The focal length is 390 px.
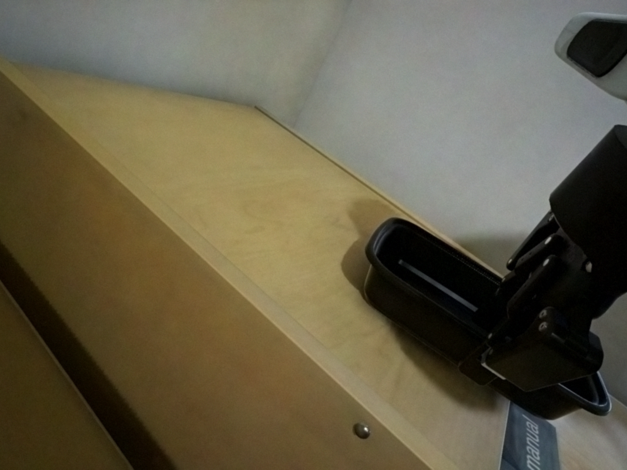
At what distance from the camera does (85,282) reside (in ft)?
1.18

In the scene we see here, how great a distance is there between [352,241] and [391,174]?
0.33 meters

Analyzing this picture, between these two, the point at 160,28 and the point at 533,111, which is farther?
the point at 533,111

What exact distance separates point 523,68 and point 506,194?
7.45 inches

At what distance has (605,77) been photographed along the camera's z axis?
17.2cm

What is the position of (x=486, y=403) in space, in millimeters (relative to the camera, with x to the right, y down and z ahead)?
(132, 128, 286)

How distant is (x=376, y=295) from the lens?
31.3cm

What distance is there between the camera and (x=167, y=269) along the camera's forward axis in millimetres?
297

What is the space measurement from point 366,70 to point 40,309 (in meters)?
0.61

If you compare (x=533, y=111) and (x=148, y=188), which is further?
(x=533, y=111)

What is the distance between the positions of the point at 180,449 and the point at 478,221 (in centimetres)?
52.9

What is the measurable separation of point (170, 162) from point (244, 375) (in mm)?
216

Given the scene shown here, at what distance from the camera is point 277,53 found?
653 millimetres

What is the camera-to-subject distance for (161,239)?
0.29 meters

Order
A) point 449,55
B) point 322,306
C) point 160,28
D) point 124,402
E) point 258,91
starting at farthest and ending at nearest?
point 258,91 → point 449,55 → point 160,28 → point 124,402 → point 322,306

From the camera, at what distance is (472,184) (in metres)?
0.63

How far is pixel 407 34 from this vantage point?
655mm

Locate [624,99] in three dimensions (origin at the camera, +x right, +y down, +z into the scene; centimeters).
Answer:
(13.6, -5.9, 16.2)

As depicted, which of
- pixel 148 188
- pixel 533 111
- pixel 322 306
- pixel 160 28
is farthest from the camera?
pixel 533 111

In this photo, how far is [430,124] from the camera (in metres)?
0.65

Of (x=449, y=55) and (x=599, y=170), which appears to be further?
(x=449, y=55)

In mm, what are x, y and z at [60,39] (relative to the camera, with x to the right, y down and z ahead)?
(-264, -205, 423)
